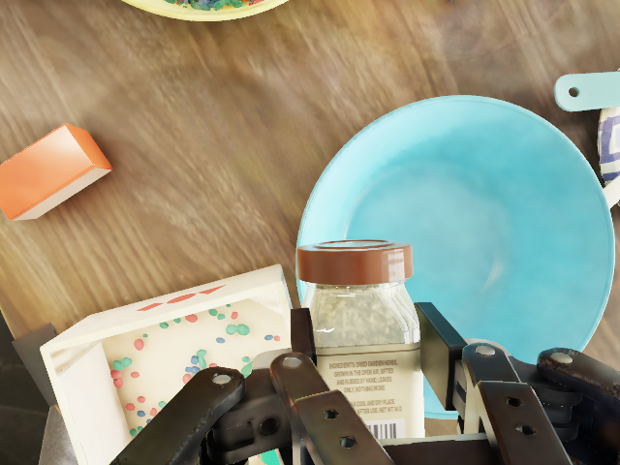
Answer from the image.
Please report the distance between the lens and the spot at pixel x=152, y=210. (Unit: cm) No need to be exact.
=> About 30 cm from the camera.
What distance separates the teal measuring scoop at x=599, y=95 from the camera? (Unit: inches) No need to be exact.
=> Looks like 11 in.
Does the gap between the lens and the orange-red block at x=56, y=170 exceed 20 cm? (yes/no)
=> Yes.
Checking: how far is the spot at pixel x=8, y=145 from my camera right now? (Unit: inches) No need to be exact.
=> About 11 in.
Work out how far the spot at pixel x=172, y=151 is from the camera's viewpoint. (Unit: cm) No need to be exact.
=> Estimated at 29 cm.
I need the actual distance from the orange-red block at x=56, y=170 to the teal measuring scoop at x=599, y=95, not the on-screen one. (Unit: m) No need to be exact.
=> That's roughly 0.32 m.
